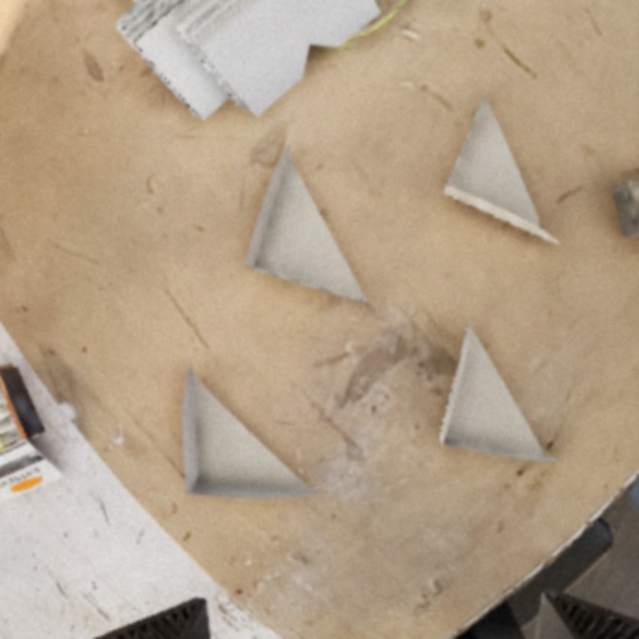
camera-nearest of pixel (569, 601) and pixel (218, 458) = pixel (569, 601)
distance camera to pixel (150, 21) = 23.6 centimeters
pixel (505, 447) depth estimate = 27.7 centimeters
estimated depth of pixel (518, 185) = 27.0 centimeters
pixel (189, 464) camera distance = 27.7 centimeters
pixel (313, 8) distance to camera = 25.2 centimeters
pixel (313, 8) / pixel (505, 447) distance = 25.7 centimeters
